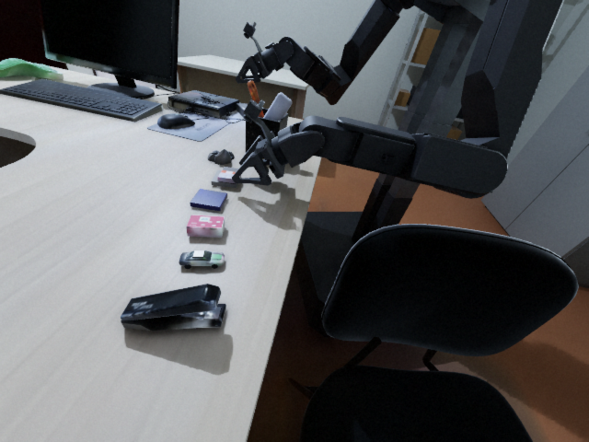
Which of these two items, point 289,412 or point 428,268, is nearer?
point 428,268

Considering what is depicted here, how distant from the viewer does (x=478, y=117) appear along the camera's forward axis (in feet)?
1.454

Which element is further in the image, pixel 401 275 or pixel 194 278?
pixel 401 275

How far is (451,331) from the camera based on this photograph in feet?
1.460

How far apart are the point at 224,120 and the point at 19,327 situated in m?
0.747

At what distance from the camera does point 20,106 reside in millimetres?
668

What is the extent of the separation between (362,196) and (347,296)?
1.745 meters

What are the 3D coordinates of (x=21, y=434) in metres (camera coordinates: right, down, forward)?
(-0.221, 0.173, 0.186)

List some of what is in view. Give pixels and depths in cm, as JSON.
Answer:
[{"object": "black office chair", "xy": [479, 302], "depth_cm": 39.2}, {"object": "small pink box", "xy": [197, 225], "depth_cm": 36.8}, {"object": "black mini computer", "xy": [229, 103], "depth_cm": 87.4}, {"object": "black keyboard", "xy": [28, 90], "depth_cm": 72.7}, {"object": "dark grey lumpy bowl", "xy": [228, 157], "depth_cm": 57.3}, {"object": "black stapler", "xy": [166, 313], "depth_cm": 24.3}]

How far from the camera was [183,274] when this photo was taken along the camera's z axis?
0.319 m

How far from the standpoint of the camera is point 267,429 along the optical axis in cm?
76.0

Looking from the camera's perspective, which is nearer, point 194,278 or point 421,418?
point 194,278

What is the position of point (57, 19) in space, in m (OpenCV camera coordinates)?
(-0.846, -0.718, 0.817)

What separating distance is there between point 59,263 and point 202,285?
0.718 ft

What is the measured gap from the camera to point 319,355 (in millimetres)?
959

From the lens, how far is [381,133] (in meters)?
0.417

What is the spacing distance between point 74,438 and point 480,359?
4.652ft

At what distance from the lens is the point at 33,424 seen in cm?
19.1
